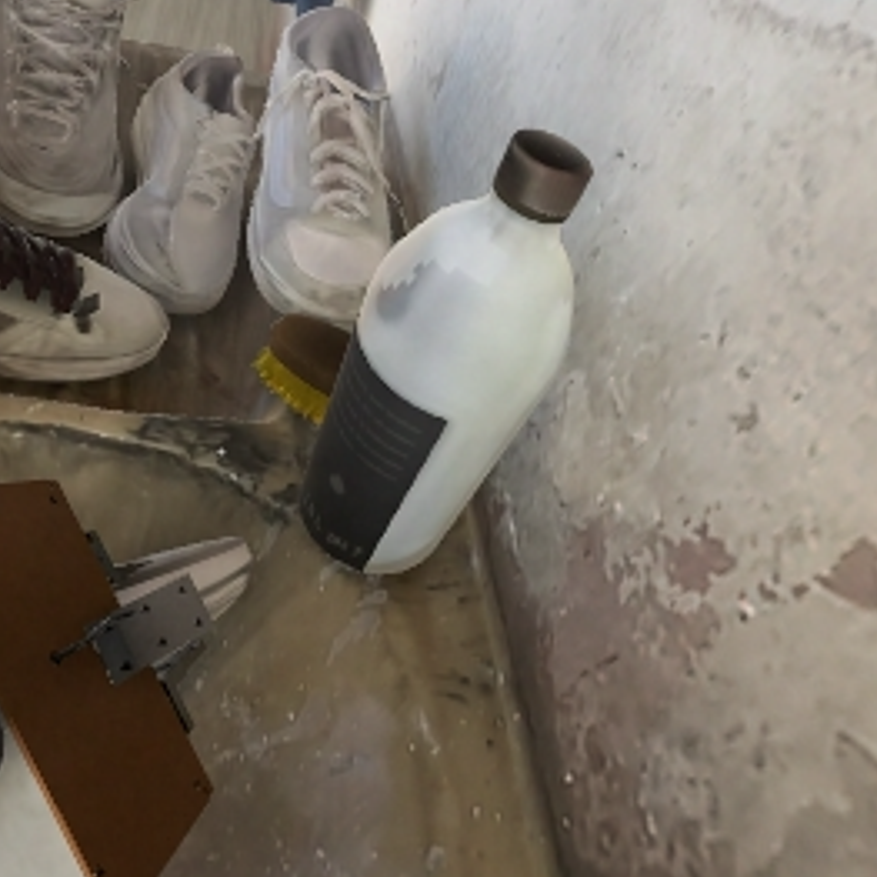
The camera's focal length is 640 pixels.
<question>Of the dark bottle cap at column 545, row 178 and the white bottle at column 411, row 425, which one is farther from the camera? Use a full sentence.</question>
<answer>Ranking the white bottle at column 411, row 425 and the dark bottle cap at column 545, row 178 by depth, the farther comes out as the white bottle.</answer>
<question>From this vantage point, how far off is the white grey sneaker at column 325, row 218 (cm)? Use a full sentence.</question>
<answer>Seen from the camera, the white grey sneaker at column 325, row 218 lies at a depth of 47.4 cm.</answer>
<question>Let me know whether the dark bottle cap at column 545, row 178 exceeds 1.9 cm in width.</question>
<answer>yes</answer>
